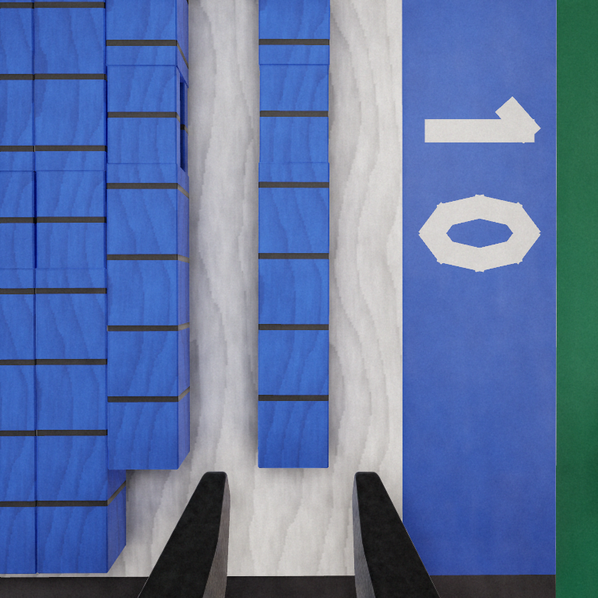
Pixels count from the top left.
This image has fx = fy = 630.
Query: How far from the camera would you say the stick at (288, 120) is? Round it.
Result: 12cm
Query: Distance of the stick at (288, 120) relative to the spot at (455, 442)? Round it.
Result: 8cm
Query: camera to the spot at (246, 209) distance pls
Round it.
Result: 14cm
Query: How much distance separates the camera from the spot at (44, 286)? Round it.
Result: 12cm
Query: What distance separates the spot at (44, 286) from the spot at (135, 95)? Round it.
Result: 4cm
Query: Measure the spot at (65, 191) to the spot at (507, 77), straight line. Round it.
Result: 10cm
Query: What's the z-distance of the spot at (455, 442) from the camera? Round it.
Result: 14cm
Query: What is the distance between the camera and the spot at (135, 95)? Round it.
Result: 12cm
